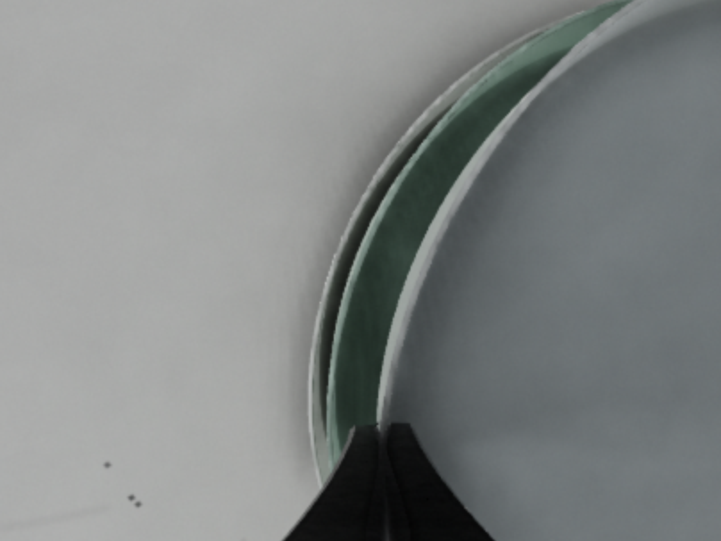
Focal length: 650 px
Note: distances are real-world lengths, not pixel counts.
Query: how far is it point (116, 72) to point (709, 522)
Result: 173 millimeters.
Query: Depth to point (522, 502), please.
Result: 140 millimeters.
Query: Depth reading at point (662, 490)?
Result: 150 millimeters.
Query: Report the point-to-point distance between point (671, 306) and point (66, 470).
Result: 146 millimeters.
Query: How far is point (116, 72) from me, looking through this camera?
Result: 145 millimeters.
